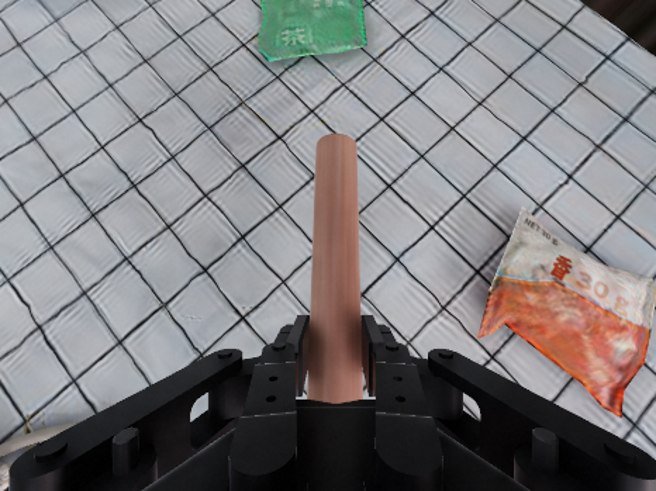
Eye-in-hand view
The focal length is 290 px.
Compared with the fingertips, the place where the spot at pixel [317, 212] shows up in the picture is higher.
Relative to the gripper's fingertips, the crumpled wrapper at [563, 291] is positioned 14.7 cm right, 1.3 cm up and 4.1 cm forward.
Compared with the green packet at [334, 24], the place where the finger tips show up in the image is lower.
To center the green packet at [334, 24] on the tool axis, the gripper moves 0.1 cm left and 23.2 cm up.
